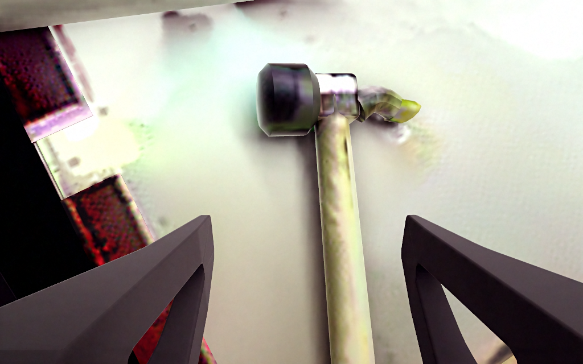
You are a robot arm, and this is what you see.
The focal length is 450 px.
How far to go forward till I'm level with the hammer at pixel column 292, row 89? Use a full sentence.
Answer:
The along-axis distance from the fingertips to the hammer works out to 3.6 inches.
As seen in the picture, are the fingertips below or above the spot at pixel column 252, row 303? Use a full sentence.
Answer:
The fingertips appear above the spot at pixel column 252, row 303 in the picture.
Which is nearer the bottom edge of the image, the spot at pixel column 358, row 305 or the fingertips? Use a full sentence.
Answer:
The spot at pixel column 358, row 305 is closer to the bottom edge than the fingertips.
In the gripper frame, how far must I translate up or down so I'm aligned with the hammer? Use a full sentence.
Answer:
The TCP, moving up or down in the tool frame to center on the hammer, needs to go 0.5 inches up.
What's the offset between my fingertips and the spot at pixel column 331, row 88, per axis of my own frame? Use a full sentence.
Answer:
Along the gripper's own axes, the spot at pixel column 331, row 88 is offset from the fingertips by 0.6 inches right, 0.4 inches up and 4.1 inches forward.
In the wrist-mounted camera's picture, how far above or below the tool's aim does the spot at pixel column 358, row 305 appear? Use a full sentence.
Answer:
To line the gripper up with the spot at pixel column 358, row 305 in its own frame, it must move 2.8 inches down.
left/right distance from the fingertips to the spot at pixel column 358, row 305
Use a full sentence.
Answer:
The lateral shift required before the jaws line up with the spot at pixel column 358, row 305 is 1.0 inches right.
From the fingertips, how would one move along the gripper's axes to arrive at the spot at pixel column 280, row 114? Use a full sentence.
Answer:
Along the gripper's own axes, the spot at pixel column 280, row 114 is offset from the fingertips by 0.4 inches left, 0.1 inches up and 3.4 inches forward.
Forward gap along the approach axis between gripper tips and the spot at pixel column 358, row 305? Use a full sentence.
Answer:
The gripper's remaining advance to be level with the spot at pixel column 358, row 305 is 1.8 inches.
